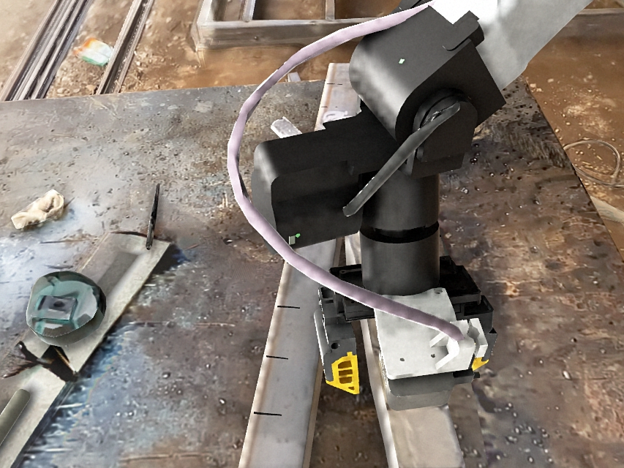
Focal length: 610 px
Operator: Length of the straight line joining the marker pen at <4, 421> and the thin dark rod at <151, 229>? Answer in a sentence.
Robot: The distance is about 24.9cm.
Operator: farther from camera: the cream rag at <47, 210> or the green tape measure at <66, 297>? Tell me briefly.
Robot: Probably the cream rag.
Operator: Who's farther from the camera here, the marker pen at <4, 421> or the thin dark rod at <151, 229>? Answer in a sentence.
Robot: The thin dark rod lies farther out.
